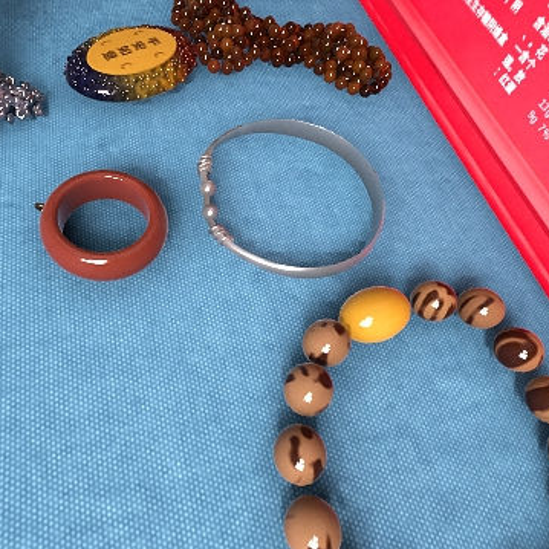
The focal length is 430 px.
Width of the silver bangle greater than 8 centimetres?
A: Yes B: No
B
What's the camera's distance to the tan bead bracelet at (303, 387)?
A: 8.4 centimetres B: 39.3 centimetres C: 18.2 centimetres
A
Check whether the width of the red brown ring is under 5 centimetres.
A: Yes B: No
A
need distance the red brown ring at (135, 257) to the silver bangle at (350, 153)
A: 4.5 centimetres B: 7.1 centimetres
B
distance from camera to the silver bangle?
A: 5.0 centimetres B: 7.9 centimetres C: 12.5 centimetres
C
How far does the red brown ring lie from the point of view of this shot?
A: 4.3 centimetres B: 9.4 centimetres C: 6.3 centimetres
B
